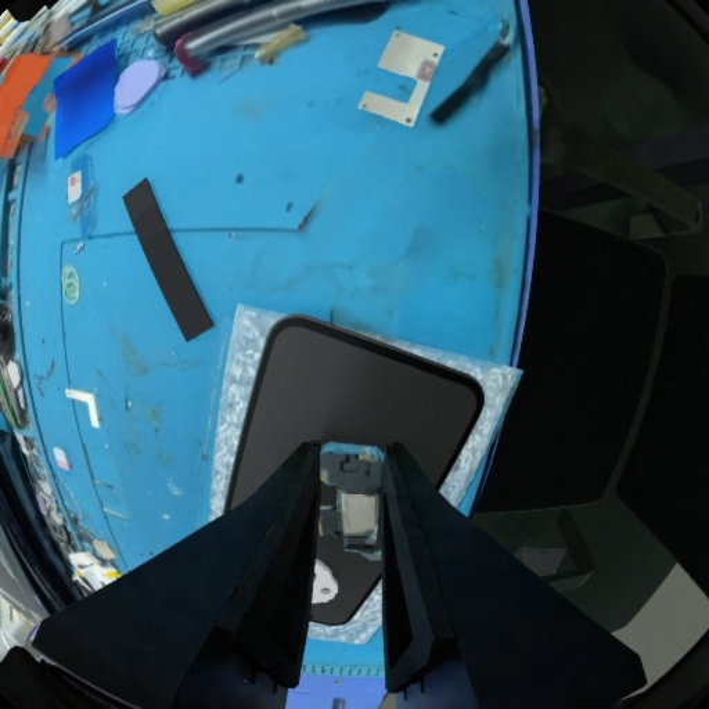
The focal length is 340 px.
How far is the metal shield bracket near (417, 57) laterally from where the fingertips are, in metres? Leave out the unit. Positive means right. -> +0.020
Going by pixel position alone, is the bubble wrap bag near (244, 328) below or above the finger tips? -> Above
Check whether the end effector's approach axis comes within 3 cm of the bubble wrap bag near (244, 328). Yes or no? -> No
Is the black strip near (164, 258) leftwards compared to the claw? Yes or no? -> Yes
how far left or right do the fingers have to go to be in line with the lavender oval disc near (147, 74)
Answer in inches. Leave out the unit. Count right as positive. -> -3.1
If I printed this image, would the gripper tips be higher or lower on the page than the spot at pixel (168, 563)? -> Higher
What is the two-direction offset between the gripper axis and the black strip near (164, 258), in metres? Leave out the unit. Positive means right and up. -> -0.064, +0.053
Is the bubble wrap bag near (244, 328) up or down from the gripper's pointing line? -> up
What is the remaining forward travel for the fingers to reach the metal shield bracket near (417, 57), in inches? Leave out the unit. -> 1.9
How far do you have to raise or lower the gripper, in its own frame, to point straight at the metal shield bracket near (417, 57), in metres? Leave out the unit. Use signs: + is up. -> +0.120
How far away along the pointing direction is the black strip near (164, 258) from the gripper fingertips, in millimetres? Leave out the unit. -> 30
